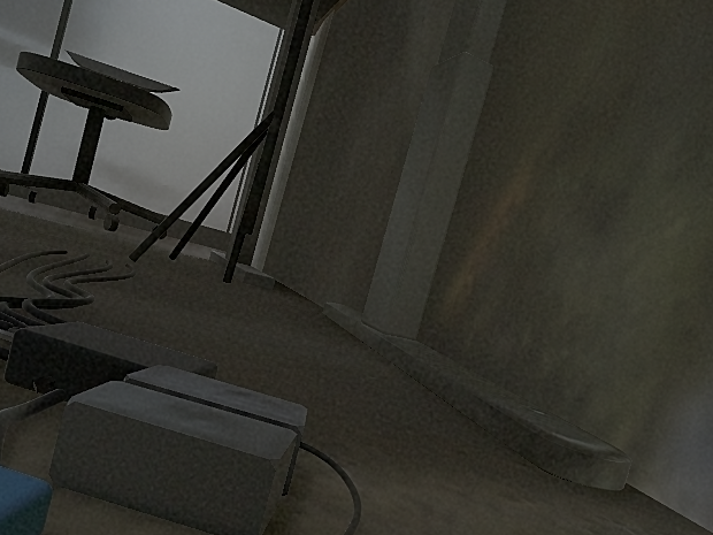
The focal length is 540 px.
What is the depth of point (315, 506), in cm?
22.3
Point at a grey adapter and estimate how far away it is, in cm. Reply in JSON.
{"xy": [117, 422], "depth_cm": 18.2}
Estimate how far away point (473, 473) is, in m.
0.322
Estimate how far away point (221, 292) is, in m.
0.890
